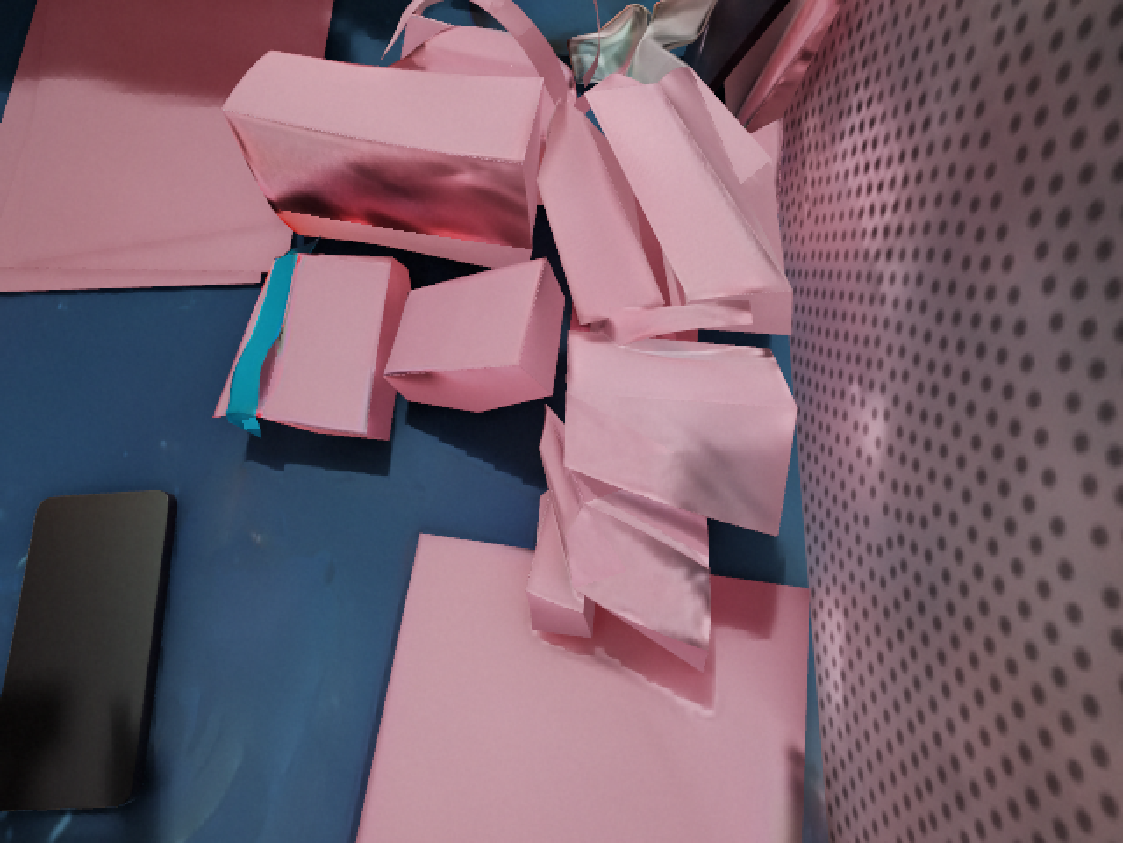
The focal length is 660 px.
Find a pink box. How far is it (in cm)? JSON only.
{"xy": [485, 322], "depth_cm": 33.0}
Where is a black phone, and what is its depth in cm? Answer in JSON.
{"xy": [76, 722], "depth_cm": 34.5}
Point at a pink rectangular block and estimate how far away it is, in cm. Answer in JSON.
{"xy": [285, 355], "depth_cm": 37.5}
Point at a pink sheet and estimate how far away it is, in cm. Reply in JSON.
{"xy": [264, 239], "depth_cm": 43.1}
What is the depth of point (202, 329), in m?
0.420
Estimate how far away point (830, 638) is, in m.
0.321
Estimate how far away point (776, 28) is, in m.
0.372
